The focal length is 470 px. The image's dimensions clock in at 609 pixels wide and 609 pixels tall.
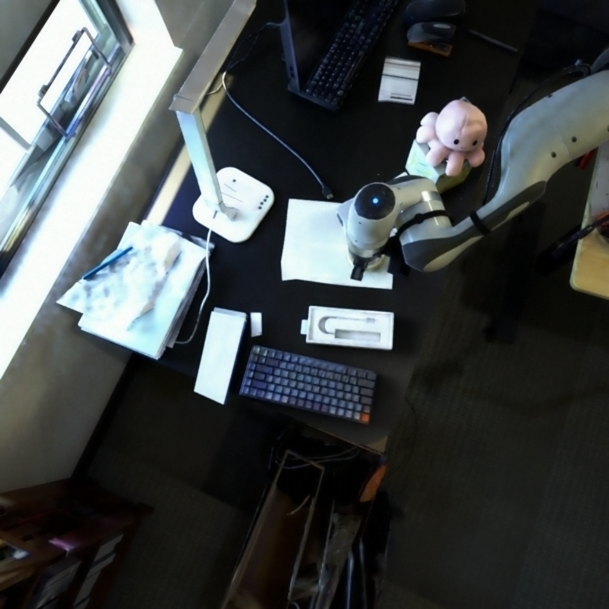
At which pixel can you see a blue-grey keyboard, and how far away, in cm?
(297,389), 110.5 cm

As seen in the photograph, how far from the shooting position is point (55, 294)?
1243 mm

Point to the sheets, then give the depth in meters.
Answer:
(160, 251), 1.172 meters

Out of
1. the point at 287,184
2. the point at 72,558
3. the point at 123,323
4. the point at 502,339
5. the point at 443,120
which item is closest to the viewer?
the point at 443,120

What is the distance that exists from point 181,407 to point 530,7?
1771mm

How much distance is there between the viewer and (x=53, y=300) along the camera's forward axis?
1.247 metres

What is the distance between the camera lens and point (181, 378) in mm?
1882

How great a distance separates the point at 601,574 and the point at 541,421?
0.540 metres

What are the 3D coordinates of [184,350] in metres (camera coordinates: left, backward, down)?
(0.299, -1.170, 0.114)

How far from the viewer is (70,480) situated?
168.7 cm

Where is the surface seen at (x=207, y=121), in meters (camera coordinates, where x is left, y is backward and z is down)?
(0.271, -1.324, -0.515)

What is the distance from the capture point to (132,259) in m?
1.174

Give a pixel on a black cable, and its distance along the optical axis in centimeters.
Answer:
(329, 194), 124.2 centimeters

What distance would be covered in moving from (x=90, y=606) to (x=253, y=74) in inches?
71.62

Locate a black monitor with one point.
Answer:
[313, 40]

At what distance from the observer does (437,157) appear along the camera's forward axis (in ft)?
3.592

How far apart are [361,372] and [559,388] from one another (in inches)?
43.55

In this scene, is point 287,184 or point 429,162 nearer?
point 429,162

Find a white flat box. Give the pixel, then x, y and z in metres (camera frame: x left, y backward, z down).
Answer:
[372, 329], at (-0.165, -1.146, 0.061)

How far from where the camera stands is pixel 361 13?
4.407ft

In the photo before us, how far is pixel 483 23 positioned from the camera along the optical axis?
4.466ft

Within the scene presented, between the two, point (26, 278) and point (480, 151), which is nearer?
point (480, 151)

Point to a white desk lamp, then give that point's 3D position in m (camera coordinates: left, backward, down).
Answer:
[226, 187], at (0.207, -1.259, -0.314)
